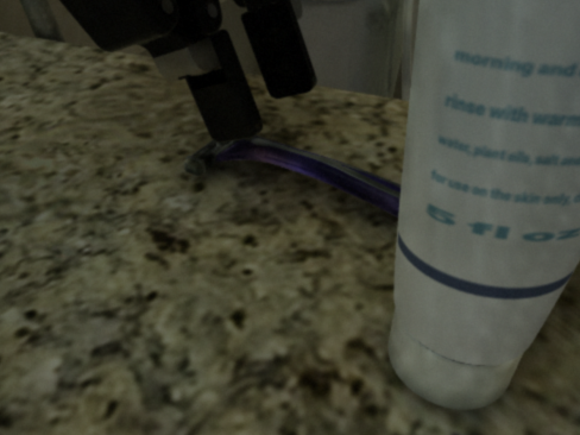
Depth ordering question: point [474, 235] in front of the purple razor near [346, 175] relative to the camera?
yes
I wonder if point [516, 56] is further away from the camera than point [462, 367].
no
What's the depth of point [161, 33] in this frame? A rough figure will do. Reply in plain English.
The range from the camera to point [161, 33] is 15 centimeters.
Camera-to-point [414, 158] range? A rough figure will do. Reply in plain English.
The picture puts point [414, 158] at a depth of 11 centimeters.
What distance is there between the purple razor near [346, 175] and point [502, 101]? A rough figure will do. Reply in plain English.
As the crow flies, the purple razor near [346, 175] to point [502, 101] is 11 centimeters.
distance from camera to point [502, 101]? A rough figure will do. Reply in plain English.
Point [502, 101] appears at a camera distance of 9 centimeters.
